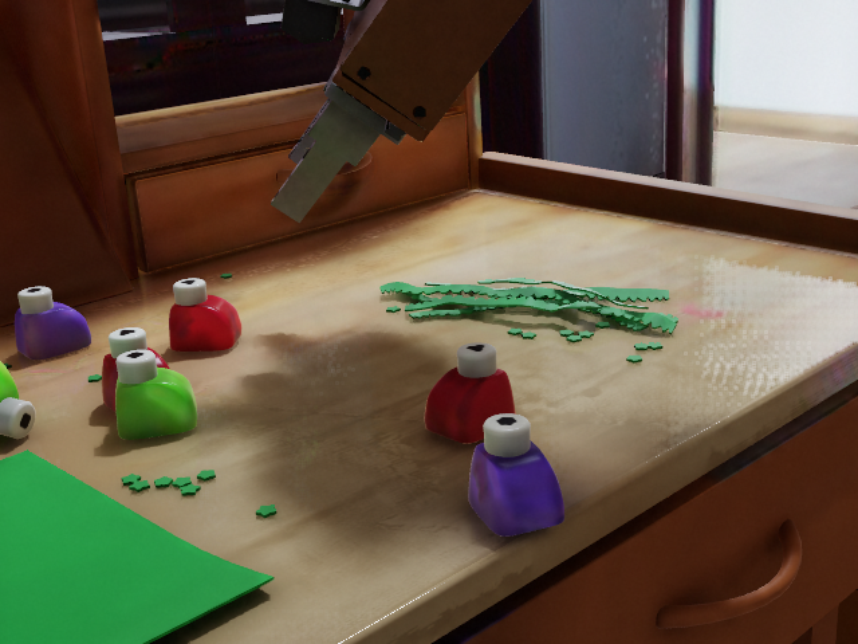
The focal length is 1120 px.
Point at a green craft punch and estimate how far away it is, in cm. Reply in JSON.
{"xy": [172, 412], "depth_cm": 44.7}
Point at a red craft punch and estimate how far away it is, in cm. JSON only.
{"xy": [479, 383], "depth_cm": 42.8}
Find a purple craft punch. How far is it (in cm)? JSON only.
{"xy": [518, 490], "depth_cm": 35.8}
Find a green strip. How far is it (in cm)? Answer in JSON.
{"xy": [633, 295], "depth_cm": 57.5}
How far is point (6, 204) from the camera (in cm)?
62.1
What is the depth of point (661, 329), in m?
0.534
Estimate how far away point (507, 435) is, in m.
0.364
